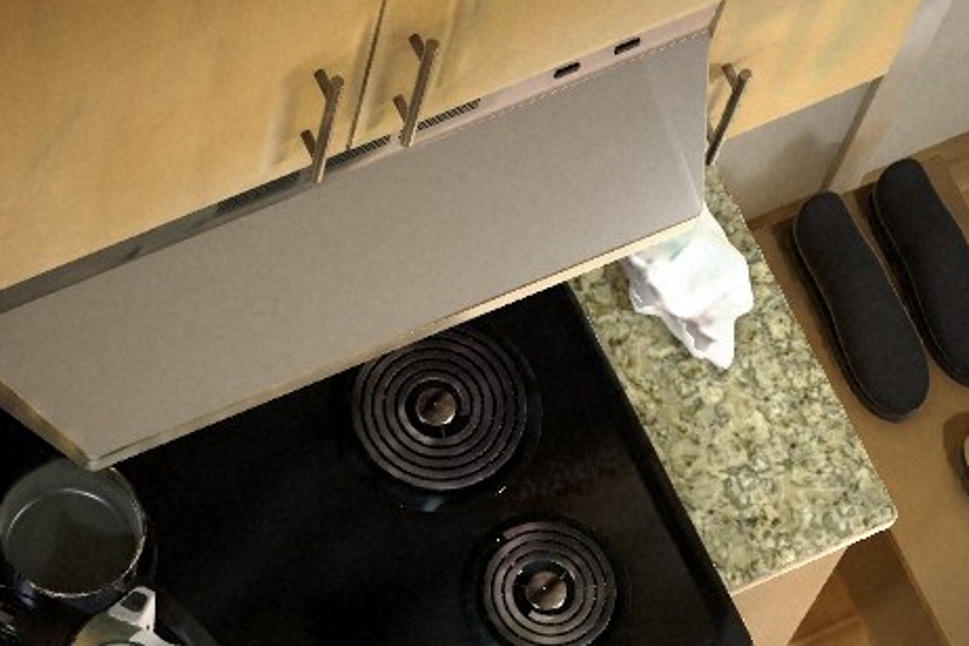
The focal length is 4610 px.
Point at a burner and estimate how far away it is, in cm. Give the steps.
Location: (567, 584)
Endpoints: (459, 594), (631, 594)
Apparent span = 631 − 459 = 172 px
Physical span ≈ 18.1 cm
Distance = focal length × physical span / apparent span = 4610 × 18.1 / 172 = 485.1 cm
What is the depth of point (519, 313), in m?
4.94
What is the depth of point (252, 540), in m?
4.82
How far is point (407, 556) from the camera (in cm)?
483.5
